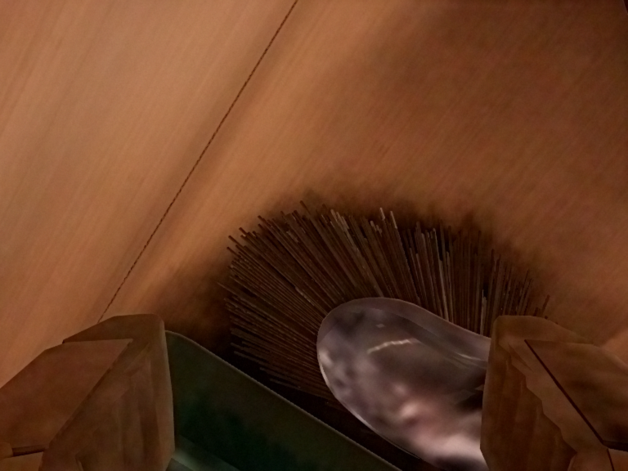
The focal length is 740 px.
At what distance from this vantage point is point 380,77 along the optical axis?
0.208 meters

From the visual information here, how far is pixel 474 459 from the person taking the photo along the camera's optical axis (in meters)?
0.203

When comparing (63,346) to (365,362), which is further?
(365,362)

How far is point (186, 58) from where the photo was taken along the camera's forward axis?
208 mm

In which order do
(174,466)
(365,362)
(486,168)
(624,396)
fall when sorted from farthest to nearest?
(486,168), (365,362), (174,466), (624,396)

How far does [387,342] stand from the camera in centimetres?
18.8

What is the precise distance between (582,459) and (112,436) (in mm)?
50

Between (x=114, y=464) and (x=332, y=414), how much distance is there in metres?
0.176

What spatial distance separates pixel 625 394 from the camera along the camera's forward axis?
0.285ft

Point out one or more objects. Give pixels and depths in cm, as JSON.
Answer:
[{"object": "dark handled brush", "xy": [437, 396], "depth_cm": 19.0}]

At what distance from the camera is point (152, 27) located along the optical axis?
206mm

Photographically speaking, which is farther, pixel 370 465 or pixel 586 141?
pixel 370 465

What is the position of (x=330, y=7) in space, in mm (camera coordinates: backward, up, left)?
(-201, 62, -5)

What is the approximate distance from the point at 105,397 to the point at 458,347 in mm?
118

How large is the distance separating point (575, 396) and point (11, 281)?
0.658 feet

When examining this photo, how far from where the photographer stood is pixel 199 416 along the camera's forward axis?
0.207m

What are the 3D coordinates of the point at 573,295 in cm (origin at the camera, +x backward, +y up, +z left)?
(-23.2, -1.9, -8.2)

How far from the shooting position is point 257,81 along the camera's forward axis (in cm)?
21.0
